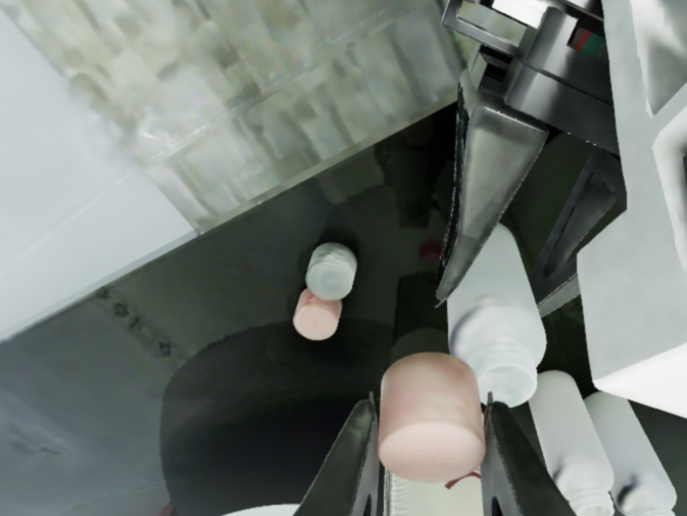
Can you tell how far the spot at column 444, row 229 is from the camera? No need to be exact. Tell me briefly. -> The range from the camera to the spot at column 444, row 229 is 22 cm.
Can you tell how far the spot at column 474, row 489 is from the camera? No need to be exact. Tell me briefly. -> The range from the camera to the spot at column 474, row 489 is 22 cm.
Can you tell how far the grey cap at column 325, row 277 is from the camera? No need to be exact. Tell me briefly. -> The range from the camera to the grey cap at column 325, row 277 is 22 cm.
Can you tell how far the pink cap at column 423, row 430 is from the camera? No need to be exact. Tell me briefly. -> The range from the camera to the pink cap at column 423, row 430 is 8 cm.
